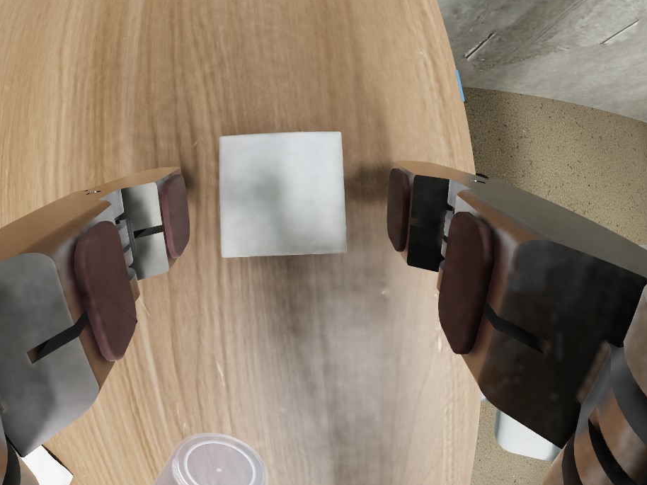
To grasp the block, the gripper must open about 5 centimeters.
